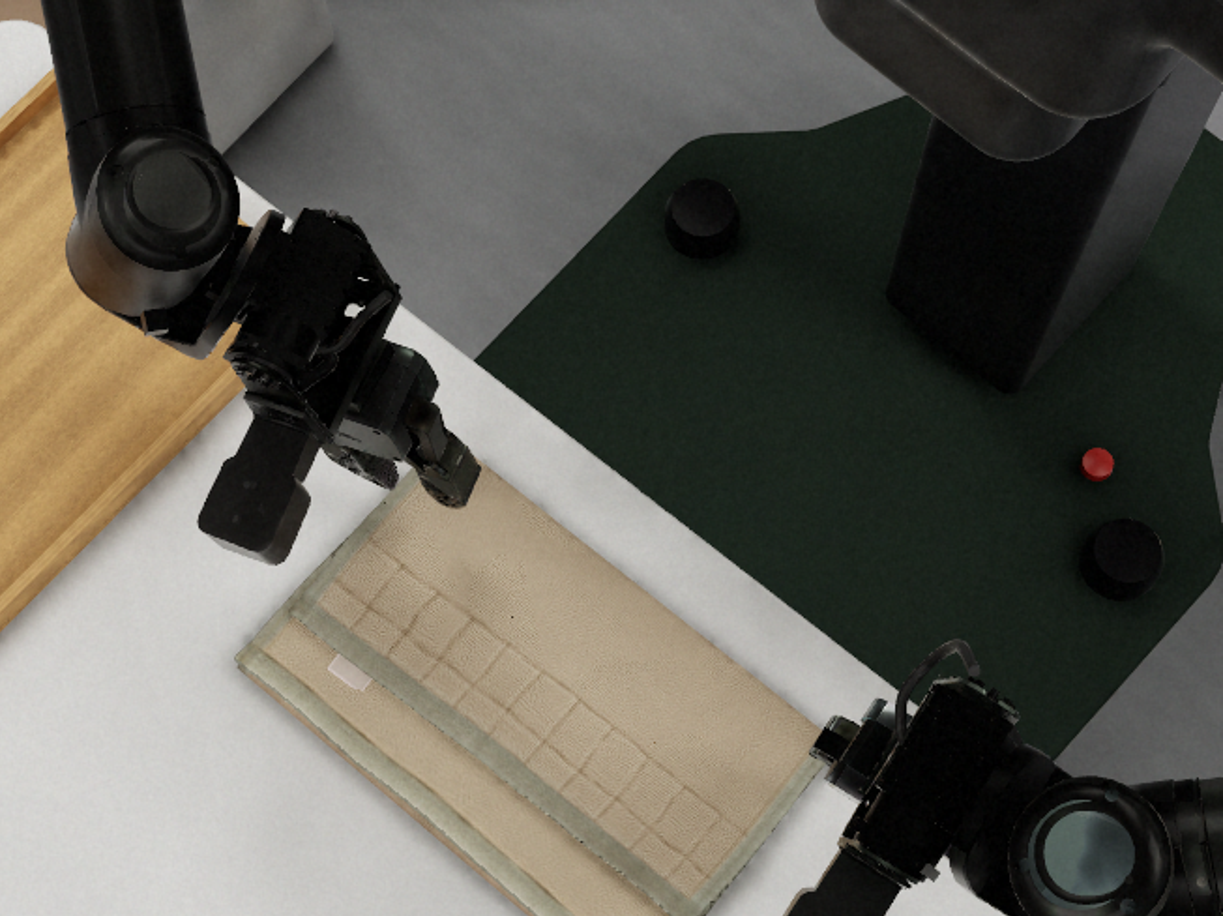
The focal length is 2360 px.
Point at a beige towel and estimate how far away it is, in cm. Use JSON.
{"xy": [493, 718], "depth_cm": 149.8}
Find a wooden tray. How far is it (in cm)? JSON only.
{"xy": [77, 529], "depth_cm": 155.1}
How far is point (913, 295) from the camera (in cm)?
203.2
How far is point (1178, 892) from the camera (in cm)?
107.5
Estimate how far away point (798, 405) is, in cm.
205.9
